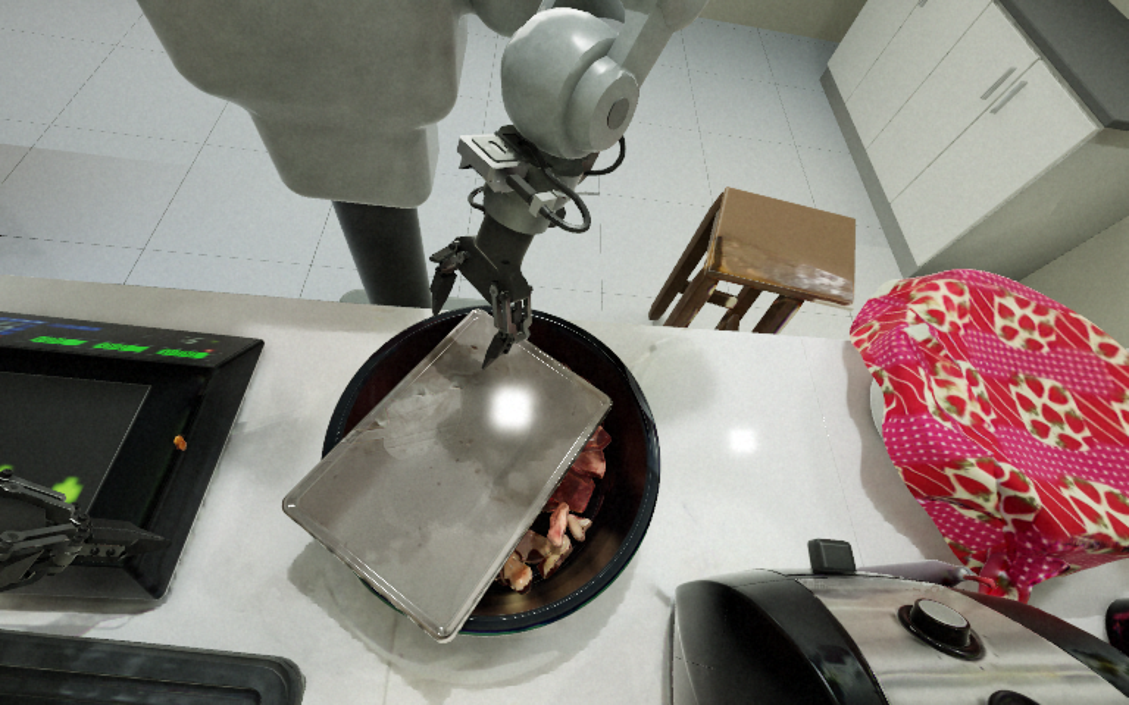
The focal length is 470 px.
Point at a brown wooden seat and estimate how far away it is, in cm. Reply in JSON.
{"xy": [759, 257], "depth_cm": 110.0}
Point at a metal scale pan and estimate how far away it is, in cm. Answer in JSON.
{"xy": [531, 417], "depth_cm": 56.7}
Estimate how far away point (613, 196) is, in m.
2.207
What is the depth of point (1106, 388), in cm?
69.4
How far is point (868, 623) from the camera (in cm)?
40.2
